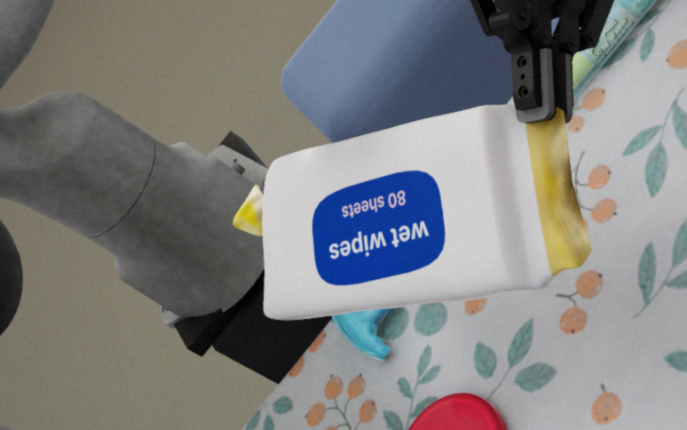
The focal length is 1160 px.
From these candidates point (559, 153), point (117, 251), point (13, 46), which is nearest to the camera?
point (559, 153)

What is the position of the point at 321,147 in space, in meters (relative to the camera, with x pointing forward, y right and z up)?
(0.702, -0.013, 0.040)

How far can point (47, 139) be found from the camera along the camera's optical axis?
989 mm

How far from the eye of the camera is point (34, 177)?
38.88 inches

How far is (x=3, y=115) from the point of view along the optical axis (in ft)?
3.360

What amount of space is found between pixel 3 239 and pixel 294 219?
167 mm

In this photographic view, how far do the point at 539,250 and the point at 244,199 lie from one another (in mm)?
522

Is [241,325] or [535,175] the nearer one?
[535,175]

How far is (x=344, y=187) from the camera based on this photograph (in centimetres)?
68.7

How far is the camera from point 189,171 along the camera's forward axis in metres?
1.078

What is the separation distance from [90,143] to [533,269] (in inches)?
19.70

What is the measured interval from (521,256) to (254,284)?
0.522 metres

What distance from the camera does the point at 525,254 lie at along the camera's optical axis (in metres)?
0.626

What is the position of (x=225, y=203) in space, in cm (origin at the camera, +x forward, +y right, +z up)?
(108.9, -10.9, 1.1)

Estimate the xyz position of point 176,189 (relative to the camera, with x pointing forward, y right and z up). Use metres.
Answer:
(1.056, -0.150, 0.023)

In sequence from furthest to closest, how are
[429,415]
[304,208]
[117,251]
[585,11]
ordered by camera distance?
[117,251], [429,415], [304,208], [585,11]

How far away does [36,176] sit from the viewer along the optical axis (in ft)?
3.241

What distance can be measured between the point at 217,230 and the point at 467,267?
483 millimetres

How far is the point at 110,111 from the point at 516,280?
53.0 centimetres

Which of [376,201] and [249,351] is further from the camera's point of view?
[249,351]

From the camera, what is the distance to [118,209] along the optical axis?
1.029 meters

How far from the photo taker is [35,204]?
1.017 meters
